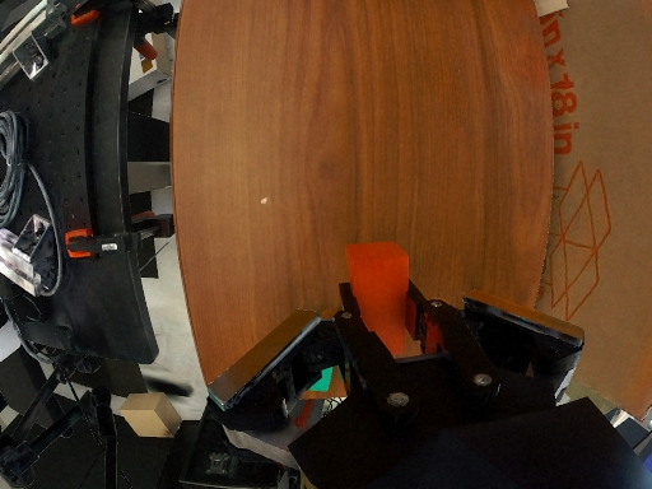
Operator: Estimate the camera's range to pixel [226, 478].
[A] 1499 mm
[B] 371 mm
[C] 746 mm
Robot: [C] 746 mm
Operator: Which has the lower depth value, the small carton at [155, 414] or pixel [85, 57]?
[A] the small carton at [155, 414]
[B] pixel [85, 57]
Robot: [B] pixel [85, 57]
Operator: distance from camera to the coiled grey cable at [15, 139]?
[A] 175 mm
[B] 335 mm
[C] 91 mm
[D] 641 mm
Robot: [A] 175 mm
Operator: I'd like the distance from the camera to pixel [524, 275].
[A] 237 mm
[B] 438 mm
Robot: [A] 237 mm
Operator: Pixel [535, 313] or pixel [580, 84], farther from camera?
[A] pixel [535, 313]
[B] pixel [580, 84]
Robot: [B] pixel [580, 84]
